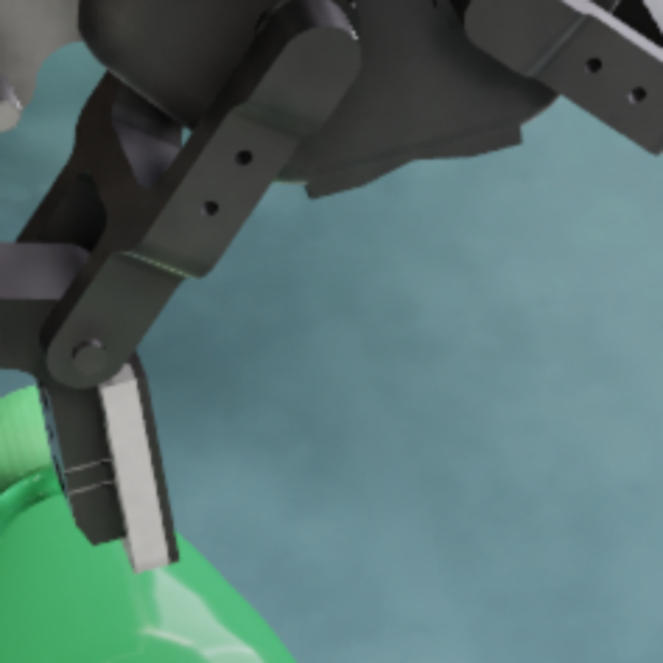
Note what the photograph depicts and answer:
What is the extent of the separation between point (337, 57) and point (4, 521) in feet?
0.64

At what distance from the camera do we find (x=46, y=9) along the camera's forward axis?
0.72 m

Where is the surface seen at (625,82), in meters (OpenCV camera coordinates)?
(0.040, -0.034, 0.743)

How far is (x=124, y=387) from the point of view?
75.8 cm

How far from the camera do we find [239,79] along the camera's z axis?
2.387 feet

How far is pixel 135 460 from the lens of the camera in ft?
2.51

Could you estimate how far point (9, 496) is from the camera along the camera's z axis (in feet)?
2.93

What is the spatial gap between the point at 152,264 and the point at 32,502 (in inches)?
6.16

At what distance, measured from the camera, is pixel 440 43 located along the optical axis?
738 mm

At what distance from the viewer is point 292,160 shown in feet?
2.44

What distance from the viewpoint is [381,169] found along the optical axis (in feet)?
2.46

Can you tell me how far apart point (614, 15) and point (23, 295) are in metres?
0.09

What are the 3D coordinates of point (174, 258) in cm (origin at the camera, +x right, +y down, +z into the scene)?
(-2.1, -1.0, 74.0)

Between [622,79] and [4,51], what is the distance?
0.281 feet

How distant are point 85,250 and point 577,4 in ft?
0.27

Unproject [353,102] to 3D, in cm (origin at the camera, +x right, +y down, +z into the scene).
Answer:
(0.3, -3.1, 73.9)

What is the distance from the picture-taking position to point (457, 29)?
28.97 inches

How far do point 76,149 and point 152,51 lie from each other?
1.50 inches
